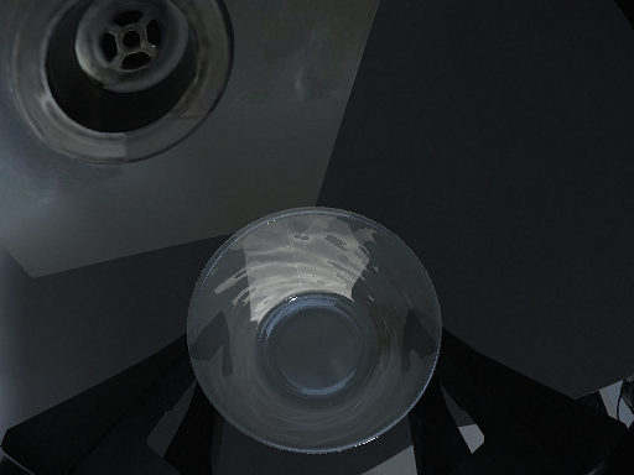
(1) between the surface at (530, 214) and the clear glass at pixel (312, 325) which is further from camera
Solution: clear glass at pixel (312, 325)
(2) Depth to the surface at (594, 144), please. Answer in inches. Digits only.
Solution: 2.5
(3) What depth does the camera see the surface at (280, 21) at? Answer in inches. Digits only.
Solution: 4.5
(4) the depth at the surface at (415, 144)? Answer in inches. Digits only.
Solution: 5.5
